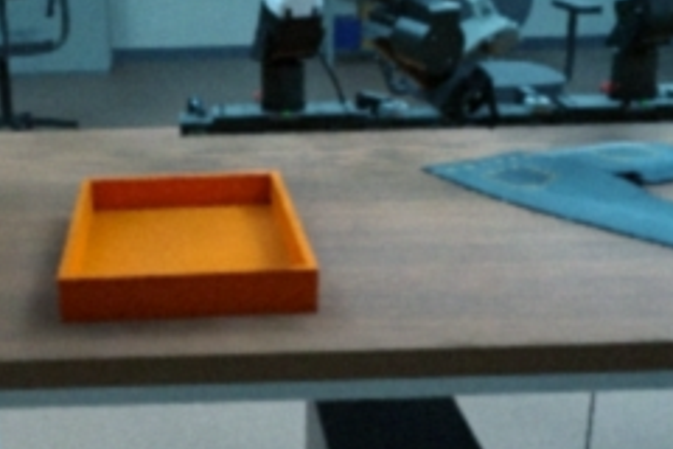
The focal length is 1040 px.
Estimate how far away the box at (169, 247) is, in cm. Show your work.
True size ≈ 20.9 cm
Edges: (64, 251), (307, 242)
Size in pixels = √((307 - 64)² + (251 - 242)²) = 243 px
Depth = focal length × true size / size in pixels = 1040 × 20.9 / 243 = 89.4 cm
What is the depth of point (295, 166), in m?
1.293
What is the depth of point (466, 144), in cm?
137.9
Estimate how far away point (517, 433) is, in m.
2.153
